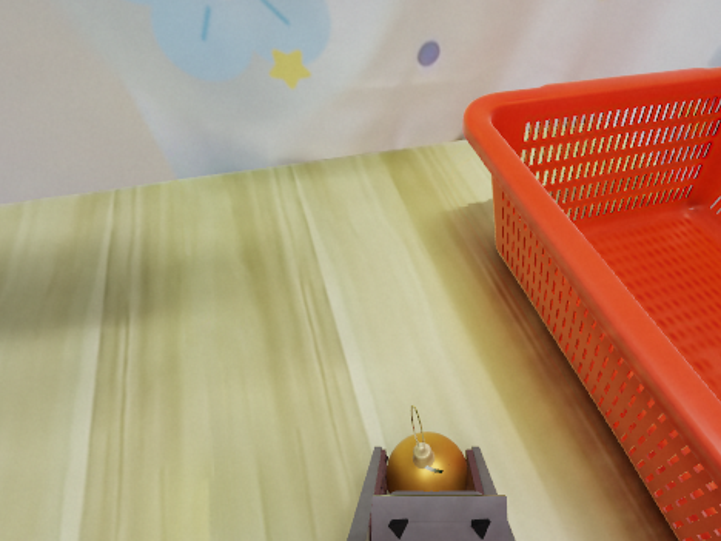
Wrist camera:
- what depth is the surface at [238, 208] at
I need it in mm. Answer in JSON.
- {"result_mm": 374}
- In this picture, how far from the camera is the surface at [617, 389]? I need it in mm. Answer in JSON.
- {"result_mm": 193}
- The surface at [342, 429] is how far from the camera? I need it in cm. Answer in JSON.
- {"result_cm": 23.5}
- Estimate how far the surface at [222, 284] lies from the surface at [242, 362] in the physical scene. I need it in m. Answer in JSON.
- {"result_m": 0.070}
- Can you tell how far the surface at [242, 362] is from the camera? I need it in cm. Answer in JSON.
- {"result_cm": 27.0}
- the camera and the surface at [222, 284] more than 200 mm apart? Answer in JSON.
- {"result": true}
